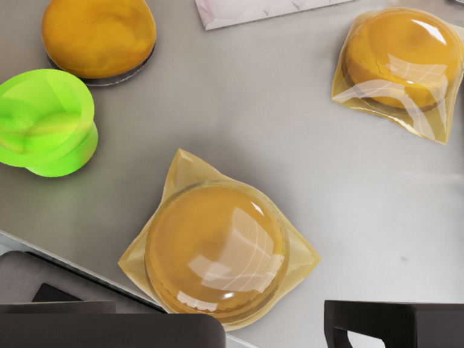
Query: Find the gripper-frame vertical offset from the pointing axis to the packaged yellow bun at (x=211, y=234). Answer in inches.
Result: 1.0 up
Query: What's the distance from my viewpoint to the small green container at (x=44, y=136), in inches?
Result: 10.7
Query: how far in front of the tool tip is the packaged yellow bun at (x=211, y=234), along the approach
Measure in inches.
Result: 1.8
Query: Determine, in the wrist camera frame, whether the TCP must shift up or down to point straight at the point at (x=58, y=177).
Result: up
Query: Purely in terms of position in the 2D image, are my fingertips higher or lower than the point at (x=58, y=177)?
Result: lower
